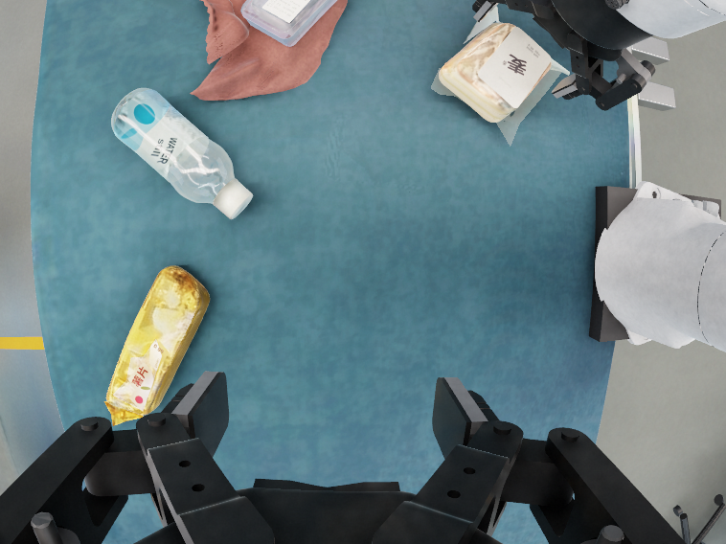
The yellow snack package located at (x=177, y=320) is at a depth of 372 millimeters.
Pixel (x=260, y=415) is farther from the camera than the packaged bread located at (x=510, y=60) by 90 millimeters.
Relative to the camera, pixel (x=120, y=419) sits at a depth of 384 millimeters.
